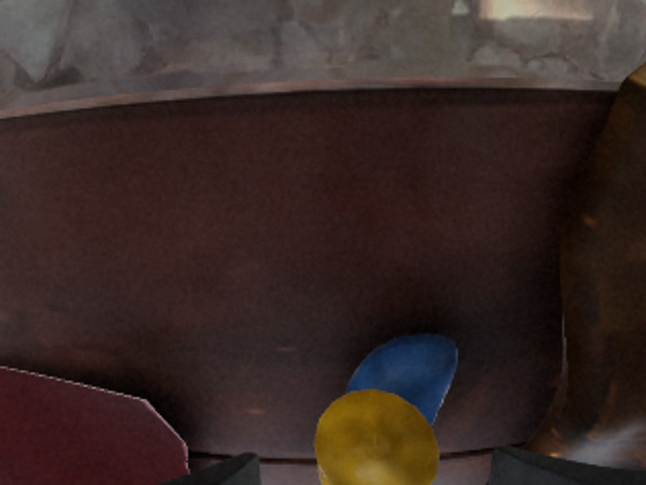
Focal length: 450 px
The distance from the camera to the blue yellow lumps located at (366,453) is 63mm.
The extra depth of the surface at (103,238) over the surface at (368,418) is 34mm.
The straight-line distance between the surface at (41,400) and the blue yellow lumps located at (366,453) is 120mm.
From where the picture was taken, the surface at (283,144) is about 89mm away.
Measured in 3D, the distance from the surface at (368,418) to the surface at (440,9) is 827mm.
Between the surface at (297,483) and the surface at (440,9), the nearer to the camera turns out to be the surface at (297,483).
